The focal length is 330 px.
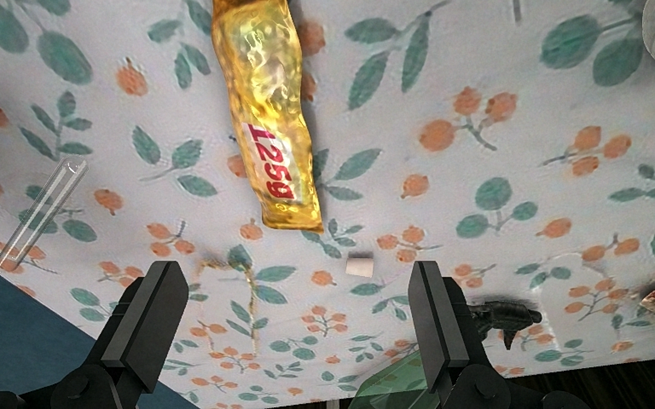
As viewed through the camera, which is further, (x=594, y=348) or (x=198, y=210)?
(x=594, y=348)

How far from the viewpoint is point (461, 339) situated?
0.306 feet

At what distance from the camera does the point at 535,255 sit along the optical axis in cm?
34.3

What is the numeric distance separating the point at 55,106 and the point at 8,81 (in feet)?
0.10

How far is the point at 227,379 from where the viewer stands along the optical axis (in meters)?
0.54

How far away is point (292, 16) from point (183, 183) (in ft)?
0.56

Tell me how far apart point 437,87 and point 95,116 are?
0.865 ft

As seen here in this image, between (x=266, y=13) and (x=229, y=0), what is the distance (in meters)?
0.03

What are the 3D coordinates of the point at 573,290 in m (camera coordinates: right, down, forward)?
(0.279, 0.098, 0.377)

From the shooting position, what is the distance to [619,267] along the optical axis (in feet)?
1.15

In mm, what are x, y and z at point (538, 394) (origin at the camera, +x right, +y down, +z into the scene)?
(55, 49, 86)

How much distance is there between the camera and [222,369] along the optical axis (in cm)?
52.1

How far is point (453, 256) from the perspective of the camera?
347mm

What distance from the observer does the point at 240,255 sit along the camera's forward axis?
0.36m

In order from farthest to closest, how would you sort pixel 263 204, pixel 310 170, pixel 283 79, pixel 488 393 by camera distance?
pixel 263 204, pixel 310 170, pixel 283 79, pixel 488 393

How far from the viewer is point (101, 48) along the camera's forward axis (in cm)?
23.0

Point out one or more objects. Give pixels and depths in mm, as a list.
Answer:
- yellow snack packet (279, 172): 251 mm
- beige cork (359, 269): 337 mm
- glass tube (64, 177): 272 mm

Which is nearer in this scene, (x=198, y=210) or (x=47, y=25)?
(x=47, y=25)
